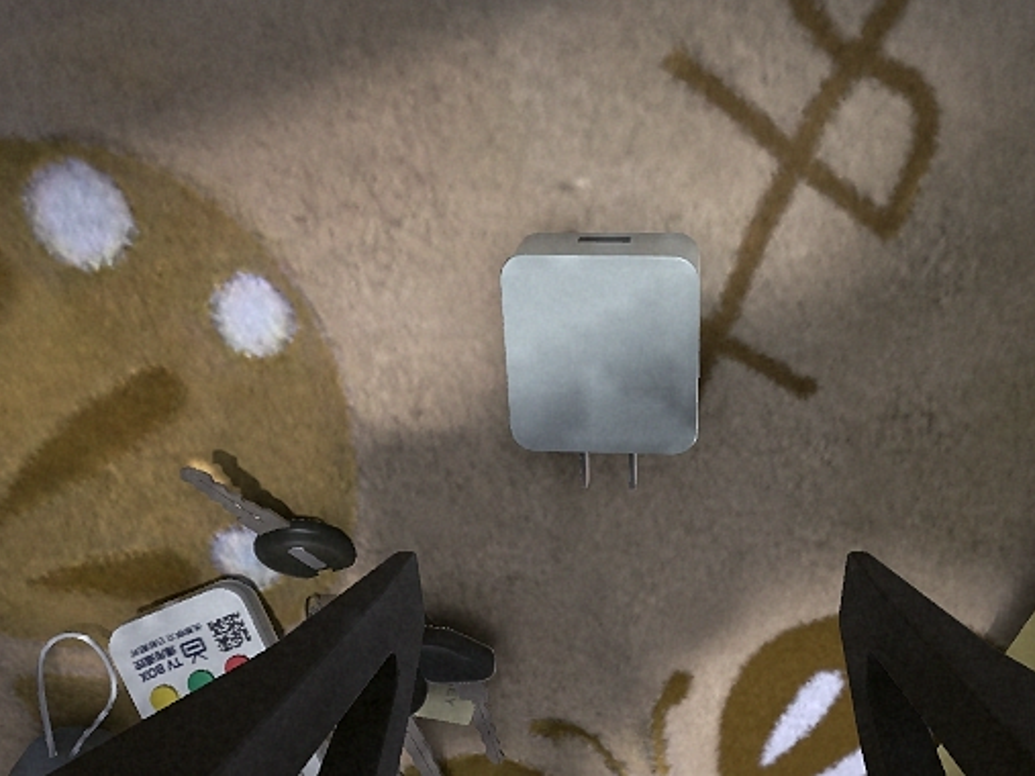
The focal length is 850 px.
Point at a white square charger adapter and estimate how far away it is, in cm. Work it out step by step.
Position in the image: (597, 342)
Edges: (600, 232), (600, 452)
Span in the image = 452 - 232 = 220 px
Physical span ≈ 5.4 cm
Depth = focal length * physical span / span in the image = 850 * 5.4 / 220 = 20.9 cm
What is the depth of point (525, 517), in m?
0.244
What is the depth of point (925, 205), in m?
0.211
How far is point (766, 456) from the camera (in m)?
0.248
